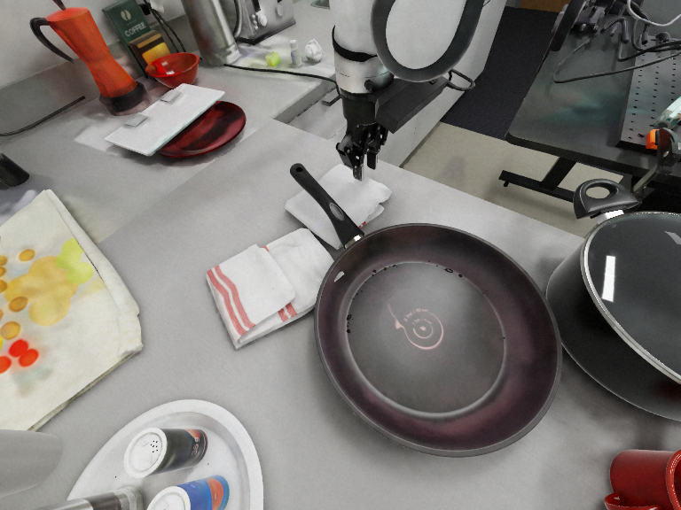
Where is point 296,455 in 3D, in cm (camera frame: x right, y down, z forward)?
(-5.4, 24.7, 33.3)

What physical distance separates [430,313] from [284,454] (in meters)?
0.273

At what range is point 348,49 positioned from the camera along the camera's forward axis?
1.155 ft

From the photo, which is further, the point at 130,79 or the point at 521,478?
the point at 130,79

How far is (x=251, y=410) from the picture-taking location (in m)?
0.363

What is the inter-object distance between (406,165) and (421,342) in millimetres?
1811

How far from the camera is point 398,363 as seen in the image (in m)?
0.380

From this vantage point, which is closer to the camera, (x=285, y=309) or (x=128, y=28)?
(x=285, y=309)

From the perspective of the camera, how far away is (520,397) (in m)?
0.332

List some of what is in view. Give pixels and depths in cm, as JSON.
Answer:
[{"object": "white cloth", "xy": [252, 311], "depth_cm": 41.3}, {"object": "black pepper canister", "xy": [176, 450], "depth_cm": 28.2}, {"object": "black pot", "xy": [588, 350], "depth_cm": 32.9}, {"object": "flat white board", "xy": [139, 138], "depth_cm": 69.0}, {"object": "dark frying pan", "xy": [485, 337], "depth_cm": 39.2}, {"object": "red bowl", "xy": [173, 66], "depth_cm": 91.7}]

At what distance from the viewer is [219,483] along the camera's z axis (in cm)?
30.3

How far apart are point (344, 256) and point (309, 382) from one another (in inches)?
7.43

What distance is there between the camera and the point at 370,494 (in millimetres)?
309

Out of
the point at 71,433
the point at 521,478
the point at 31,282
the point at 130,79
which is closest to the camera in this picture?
the point at 521,478

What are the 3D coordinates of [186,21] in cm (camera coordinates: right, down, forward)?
(-56.4, -85.7, 99.3)

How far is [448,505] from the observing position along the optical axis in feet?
0.984

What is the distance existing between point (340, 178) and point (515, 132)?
0.331m

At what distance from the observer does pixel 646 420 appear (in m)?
0.330
